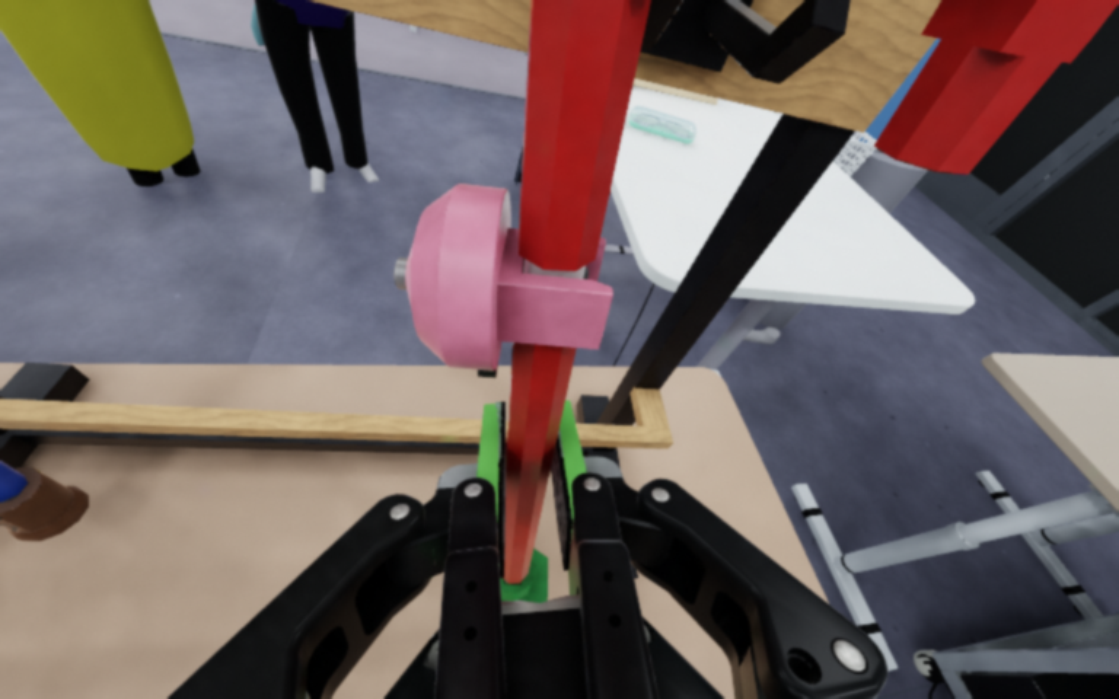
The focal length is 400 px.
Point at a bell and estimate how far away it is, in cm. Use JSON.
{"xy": [483, 305], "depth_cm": 7.2}
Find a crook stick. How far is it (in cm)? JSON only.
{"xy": [599, 51], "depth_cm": 5.4}
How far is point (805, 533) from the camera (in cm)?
139.1
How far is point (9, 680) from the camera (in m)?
0.233
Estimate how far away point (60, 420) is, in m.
0.202
